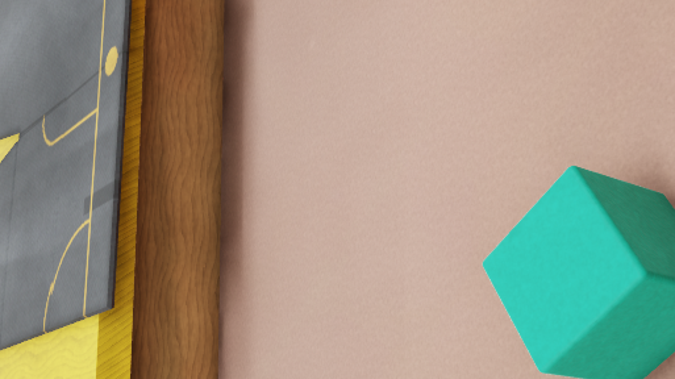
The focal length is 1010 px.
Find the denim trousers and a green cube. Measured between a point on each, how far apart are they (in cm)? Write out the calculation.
Denim trousers: at (30, 58), depth ≈ 68.5 cm
Green cube: at (625, 288), depth ≈ 30.4 cm
Offset across the image ≈ 31.8 cm
Depth offset = 68.5 - 30.4 = 38.1 cm
Straight-line distance = sqrt(offset across the image^2 + depth offset^2) = sqrt(31.8^2 + 38.1^2) = 49.6 cm
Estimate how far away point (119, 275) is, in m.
0.549
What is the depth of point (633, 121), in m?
0.374
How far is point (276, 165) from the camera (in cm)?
57.6
